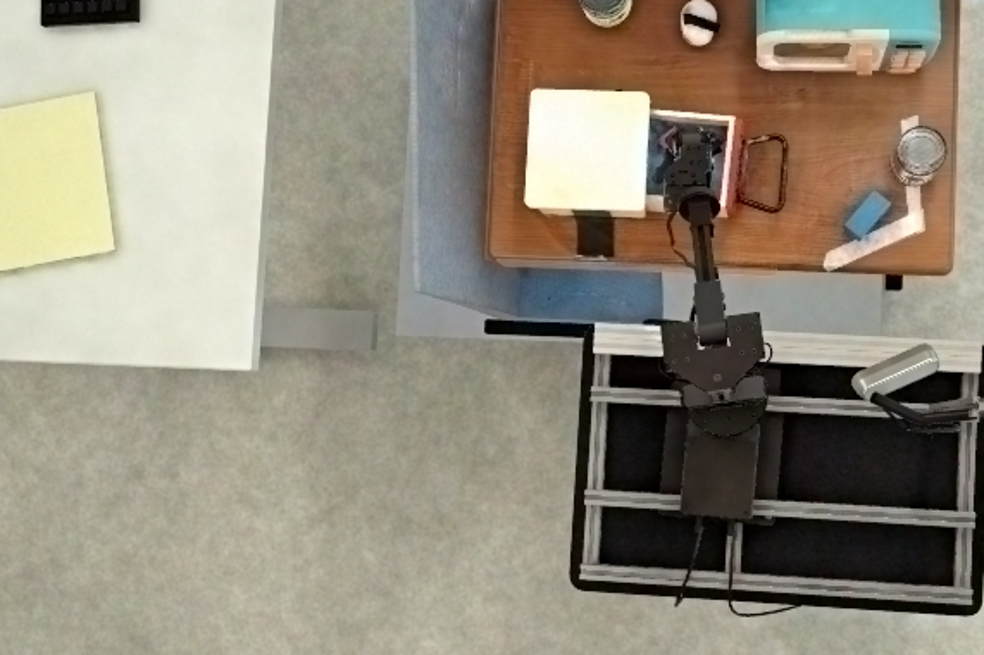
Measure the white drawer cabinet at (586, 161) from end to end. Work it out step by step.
Real span: about 21.8 cm
Edges: (582, 255), (590, 89)
Span in the image = sqrt((590 - 582)^2 + (255 - 89)^2) = 166 px
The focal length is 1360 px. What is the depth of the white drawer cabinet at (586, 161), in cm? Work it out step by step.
Depth = focal length * real span / span in the image = 1360 * 21.8 / 166 = 178.6 cm
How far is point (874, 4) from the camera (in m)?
1.608
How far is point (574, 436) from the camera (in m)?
2.407
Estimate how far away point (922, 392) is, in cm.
174.1
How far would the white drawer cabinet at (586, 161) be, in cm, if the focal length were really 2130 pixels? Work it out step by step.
Depth = focal length * real span / span in the image = 2130 * 21.8 / 166 = 279.7 cm
